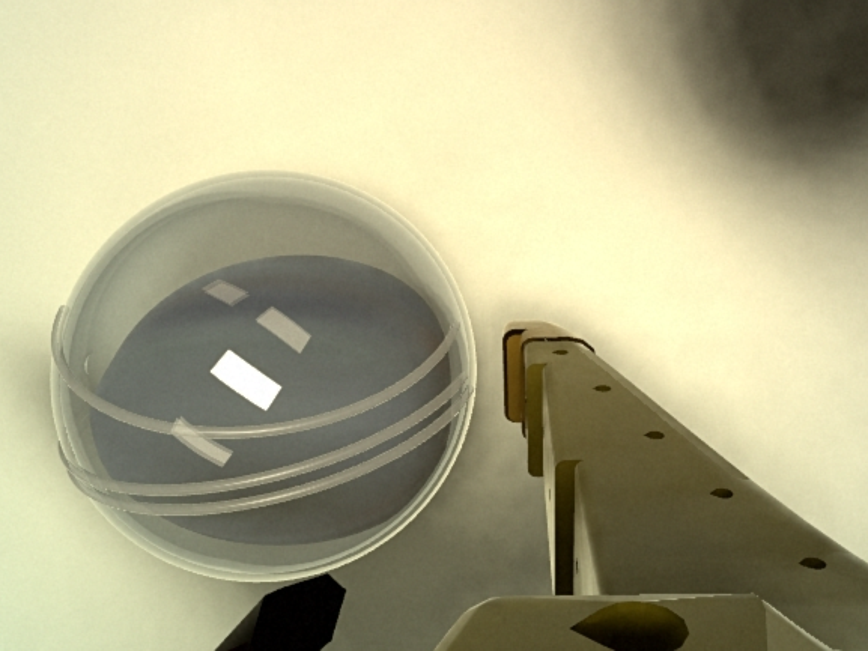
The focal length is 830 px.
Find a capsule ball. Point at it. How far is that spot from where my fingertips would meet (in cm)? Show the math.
Where the fingertips would meet: at (401, 346), depth ≈ 10.7 cm
Capsule ball: at (294, 342), depth ≈ 8.1 cm
Forward = object depth - fingertip depth = 8.1 - 10.7 = -2.6 cm
Right of the fingertips ≈ -0.7 cm
Down from the fingertips ≈ -0.2 cm
Straight-line distance = sqrt(forward^2 + right^2 + down^2) = sqrt((-2.6)^2 + (-0.7)^2 + (-0.2)^2) = 2.7 cm
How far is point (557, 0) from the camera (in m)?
0.122
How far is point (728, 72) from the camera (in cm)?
12.1
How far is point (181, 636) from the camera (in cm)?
13.5
